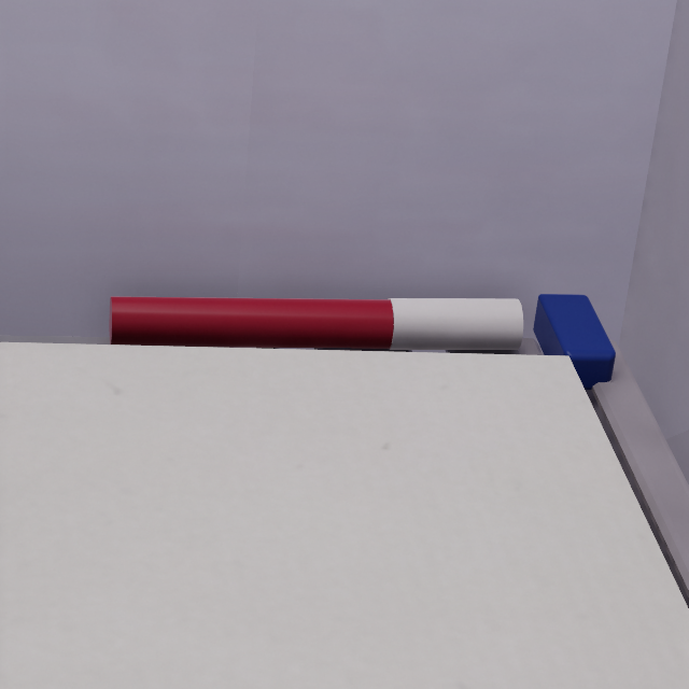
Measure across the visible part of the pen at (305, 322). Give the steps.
Physical size ≈ 9.1 cm
Edges: (108, 322), (523, 324)
Size in the image = √((523 − 108)² + (324 − 322)²) = 415 px
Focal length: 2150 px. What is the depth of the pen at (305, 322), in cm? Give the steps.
Depth = focal length × physical size ÷ size in the image = 2150 × 9.1 ÷ 415 = 47.1 cm
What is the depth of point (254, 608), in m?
0.368
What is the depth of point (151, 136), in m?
0.490
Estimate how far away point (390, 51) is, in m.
0.486
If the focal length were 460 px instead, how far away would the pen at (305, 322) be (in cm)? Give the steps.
Depth = focal length × physical size ÷ size in the image = 460 × 9.1 ÷ 415 = 10.1 cm
